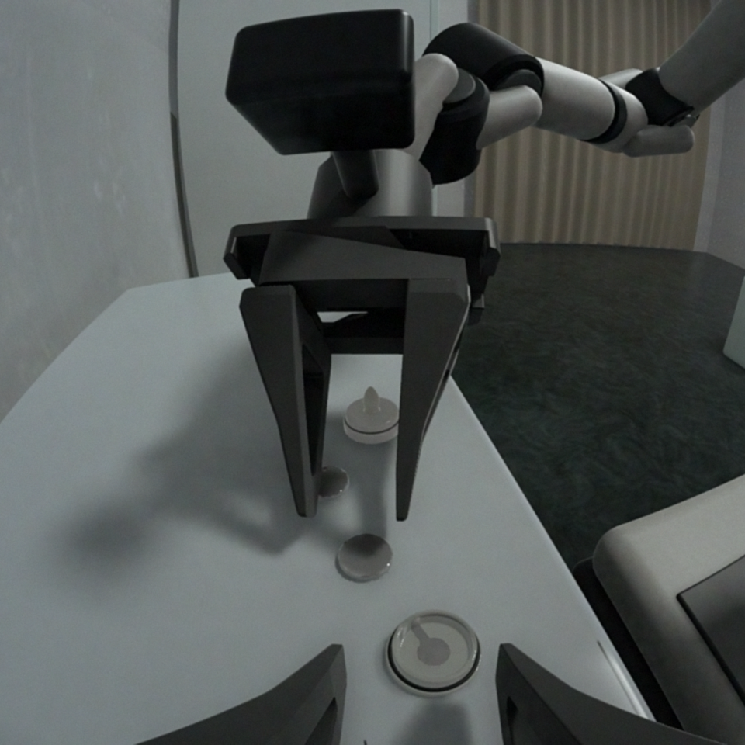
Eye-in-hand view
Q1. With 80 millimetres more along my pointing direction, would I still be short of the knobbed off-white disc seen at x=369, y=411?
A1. Yes

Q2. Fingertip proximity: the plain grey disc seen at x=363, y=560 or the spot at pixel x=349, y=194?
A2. plain grey disc seen at x=363, y=560

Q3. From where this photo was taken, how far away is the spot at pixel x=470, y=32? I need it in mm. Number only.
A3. 189

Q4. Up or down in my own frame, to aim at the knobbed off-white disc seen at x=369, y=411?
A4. up

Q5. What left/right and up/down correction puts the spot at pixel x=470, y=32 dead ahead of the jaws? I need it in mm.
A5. right by 31; up by 272

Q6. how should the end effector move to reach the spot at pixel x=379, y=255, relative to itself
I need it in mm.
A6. left by 14; up by 111; forward by 54

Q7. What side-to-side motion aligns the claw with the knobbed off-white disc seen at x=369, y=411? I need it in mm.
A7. left by 24

